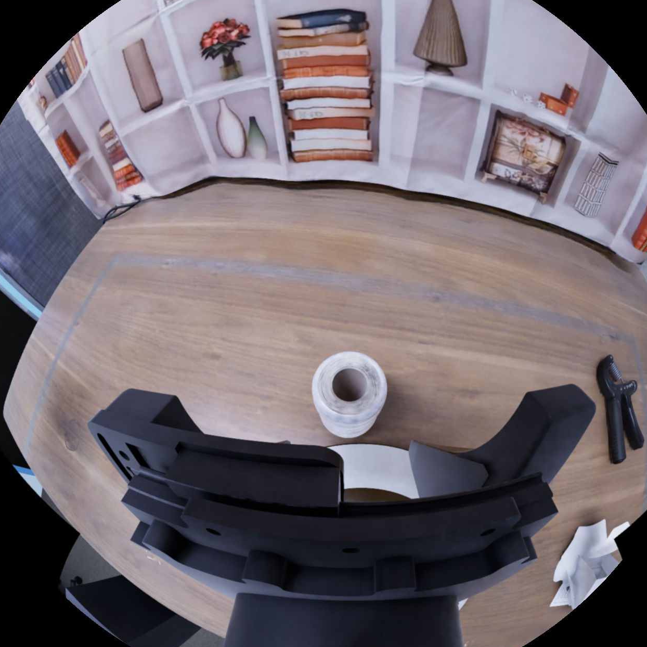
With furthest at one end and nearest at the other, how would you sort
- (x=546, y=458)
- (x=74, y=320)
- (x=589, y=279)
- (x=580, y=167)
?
(x=74, y=320)
(x=589, y=279)
(x=580, y=167)
(x=546, y=458)

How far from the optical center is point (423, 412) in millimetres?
240

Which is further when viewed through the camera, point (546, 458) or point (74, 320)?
point (74, 320)

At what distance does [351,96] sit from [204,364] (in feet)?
1.39

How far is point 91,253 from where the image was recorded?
452mm

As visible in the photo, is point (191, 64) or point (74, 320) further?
point (74, 320)

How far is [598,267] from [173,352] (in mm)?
772

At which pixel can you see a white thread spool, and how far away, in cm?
(346,414), 15.1 cm

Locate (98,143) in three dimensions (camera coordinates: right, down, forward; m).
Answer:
(-0.610, -0.480, 0.398)

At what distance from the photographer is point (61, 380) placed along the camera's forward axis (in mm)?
284

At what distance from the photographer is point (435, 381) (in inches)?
10.04

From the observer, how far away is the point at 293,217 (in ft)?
1.34

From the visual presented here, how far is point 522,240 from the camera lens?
35.4cm

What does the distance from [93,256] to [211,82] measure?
0.46 metres

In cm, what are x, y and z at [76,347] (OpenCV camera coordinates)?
(-43.5, 4.3, 31.6)

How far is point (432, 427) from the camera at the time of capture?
0.759ft

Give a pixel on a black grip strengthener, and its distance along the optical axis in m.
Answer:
(613, 396), 0.185 m

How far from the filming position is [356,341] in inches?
11.27

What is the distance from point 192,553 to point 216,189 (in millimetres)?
612
